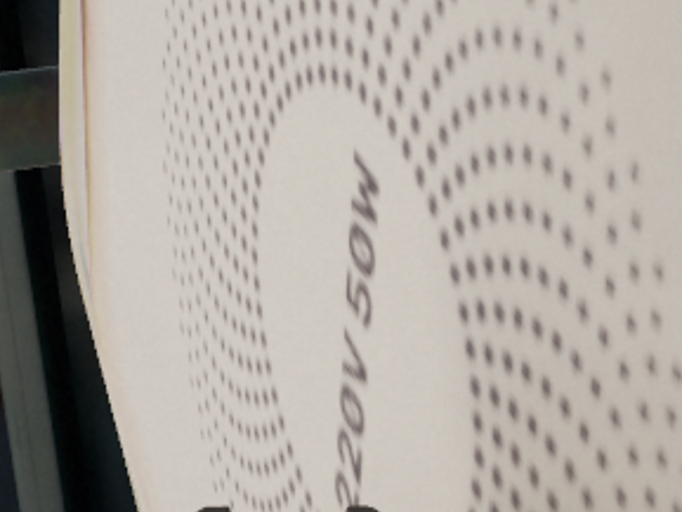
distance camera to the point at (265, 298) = 24 centimetres
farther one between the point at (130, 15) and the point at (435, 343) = The point at (130, 15)
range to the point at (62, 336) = 81 centimetres
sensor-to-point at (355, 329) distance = 21 centimetres
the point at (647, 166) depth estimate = 15 centimetres
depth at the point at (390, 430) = 21 centimetres
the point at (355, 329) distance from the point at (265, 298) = 3 centimetres
